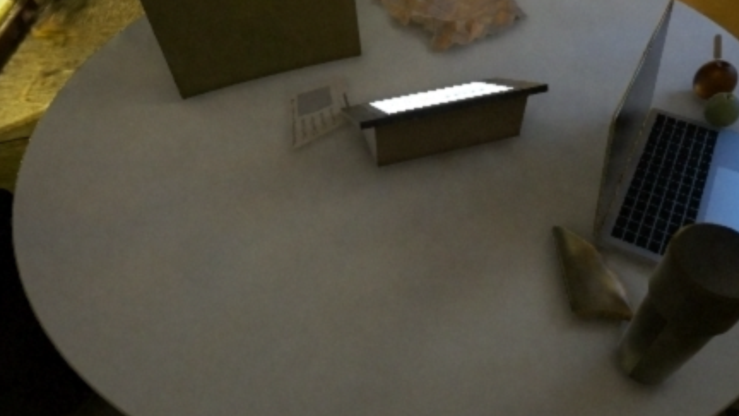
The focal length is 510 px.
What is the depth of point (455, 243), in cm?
73.7
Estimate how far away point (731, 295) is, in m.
0.433
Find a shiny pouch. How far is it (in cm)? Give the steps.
Position in the image: (587, 295)
Edge pixels: (562, 282), (610, 268)
Size in pixels = √((610 - 562)² + (282 - 268)²) = 50 px
Real size ≈ 6.7 cm
Depth = focal length × real size / size in pixels = 510 × 6.7 / 50 = 68.3 cm
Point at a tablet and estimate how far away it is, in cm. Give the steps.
Position in the image: (402, 129)
Edge pixels: (364, 136), (526, 104)
Size in pixels = √((526 - 364)² + (136 - 104)²) = 165 px
Real size ≈ 27.0 cm
Depth = focal length × real size / size in pixels = 510 × 27.0 / 165 = 83.5 cm
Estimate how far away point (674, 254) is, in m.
0.461
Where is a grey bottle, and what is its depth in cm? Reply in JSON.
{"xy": [722, 278], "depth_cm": 44.4}
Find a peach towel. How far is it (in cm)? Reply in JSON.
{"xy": [443, 5], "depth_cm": 115.7}
